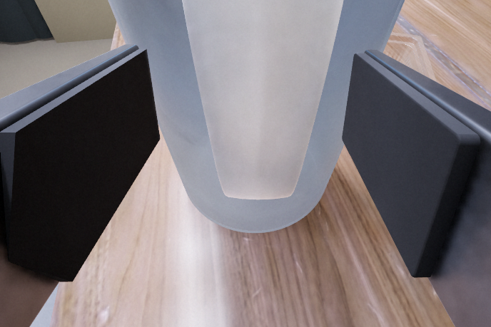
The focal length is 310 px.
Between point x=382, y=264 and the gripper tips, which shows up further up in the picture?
the gripper tips

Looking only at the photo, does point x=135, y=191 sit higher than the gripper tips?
no

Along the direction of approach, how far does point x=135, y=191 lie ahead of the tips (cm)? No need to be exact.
14 cm

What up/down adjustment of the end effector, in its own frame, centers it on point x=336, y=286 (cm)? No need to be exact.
17 cm down

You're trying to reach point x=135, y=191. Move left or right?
left

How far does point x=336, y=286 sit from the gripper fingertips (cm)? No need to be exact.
19 cm

